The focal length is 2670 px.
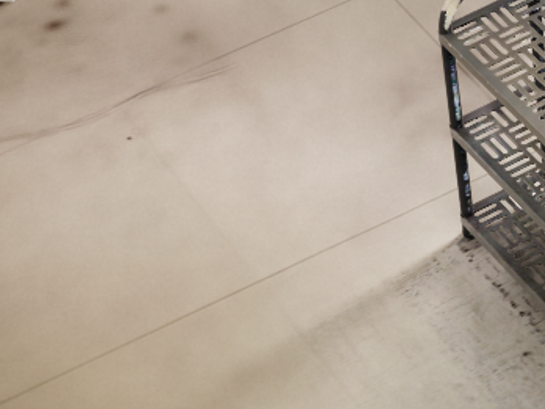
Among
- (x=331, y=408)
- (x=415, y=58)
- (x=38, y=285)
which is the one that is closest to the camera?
(x=331, y=408)

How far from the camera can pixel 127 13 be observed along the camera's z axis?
5412 mm

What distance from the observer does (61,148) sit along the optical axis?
5139 mm

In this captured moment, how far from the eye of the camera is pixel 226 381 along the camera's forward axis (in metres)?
4.637

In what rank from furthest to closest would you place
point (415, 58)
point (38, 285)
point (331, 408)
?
point (415, 58) → point (38, 285) → point (331, 408)

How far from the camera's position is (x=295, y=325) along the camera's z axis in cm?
471.4

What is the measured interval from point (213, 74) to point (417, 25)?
0.414 meters

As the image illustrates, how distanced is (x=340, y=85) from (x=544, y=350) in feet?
2.695

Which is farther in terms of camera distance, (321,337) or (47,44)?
(47,44)

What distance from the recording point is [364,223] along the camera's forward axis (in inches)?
192.08

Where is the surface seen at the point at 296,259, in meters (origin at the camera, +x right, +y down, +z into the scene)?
(0.044, 0.099, 4.834)

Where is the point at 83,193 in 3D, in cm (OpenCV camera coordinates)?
(-35.5, -2.1, 503.7)

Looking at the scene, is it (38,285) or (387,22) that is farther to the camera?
(387,22)

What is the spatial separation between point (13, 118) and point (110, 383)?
2.505 feet

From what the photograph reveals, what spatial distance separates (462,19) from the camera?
4.508 m

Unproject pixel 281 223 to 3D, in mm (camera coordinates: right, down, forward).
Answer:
(16, 35, 4908)

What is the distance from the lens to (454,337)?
4.641 meters

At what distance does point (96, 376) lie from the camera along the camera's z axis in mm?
4687

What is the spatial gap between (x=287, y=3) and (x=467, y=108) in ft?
1.655

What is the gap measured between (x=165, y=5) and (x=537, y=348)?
1.245m

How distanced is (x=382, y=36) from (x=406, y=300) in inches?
28.73

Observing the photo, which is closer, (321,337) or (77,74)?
(321,337)

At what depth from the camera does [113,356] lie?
185.71 inches
